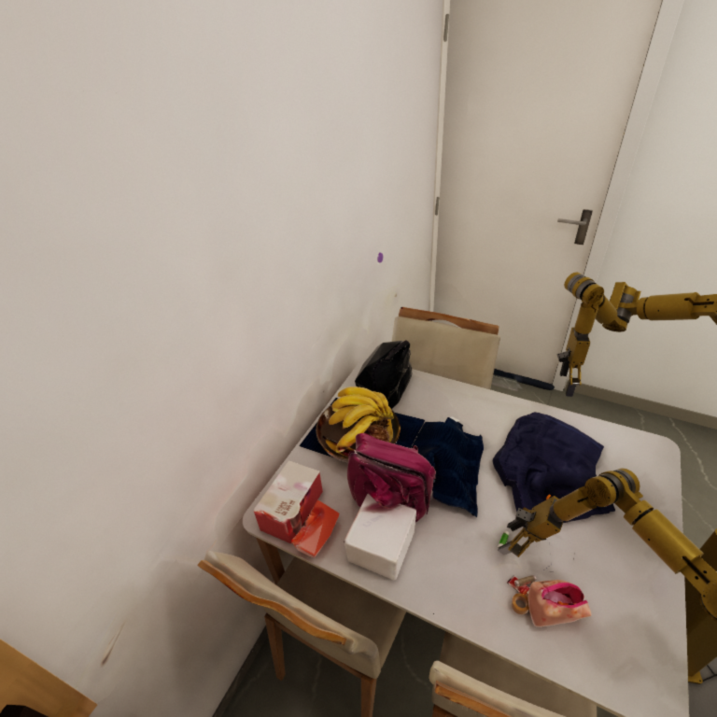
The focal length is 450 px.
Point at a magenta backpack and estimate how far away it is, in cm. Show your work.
Pixel: (387, 484)
Edge pixels: (347, 467), (432, 487)
Size in pixels = √((432 - 347)² + (487 - 467)²) = 87 px
True size ≈ 25.0 cm
Depth = focal length × true size / size in pixels = 450 × 25.0 / 87 = 129.3 cm
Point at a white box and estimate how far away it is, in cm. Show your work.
Pixel: (385, 537)
Edge pixels: (355, 516), (406, 536)
Size in pixels = √((406 - 355)² + (536 - 516)²) = 55 px
True size ≈ 15.0 cm
Depth = focal length × true size / size in pixels = 450 × 15.0 / 55 = 122.7 cm
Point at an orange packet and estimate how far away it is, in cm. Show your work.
Pixel: (303, 541)
Edge pixels: (301, 551), (330, 507)
Size in pixels = √((330 - 301)² + (551 - 507)²) = 53 px
True size ≈ 14.8 cm
Depth = focal length × true size / size in pixels = 450 × 14.8 / 53 = 125.7 cm
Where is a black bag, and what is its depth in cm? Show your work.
Pixel: (389, 361)
Edge pixels: (375, 392), (407, 340)
Size in pixels = √((407 - 375)² + (392 - 340)²) = 61 px
True size ≈ 23.0 cm
Depth = focal length × true size / size in pixels = 450 × 23.0 / 61 = 169.7 cm
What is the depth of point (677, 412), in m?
2.611
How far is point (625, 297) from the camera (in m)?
1.534
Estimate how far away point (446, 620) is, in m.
1.148
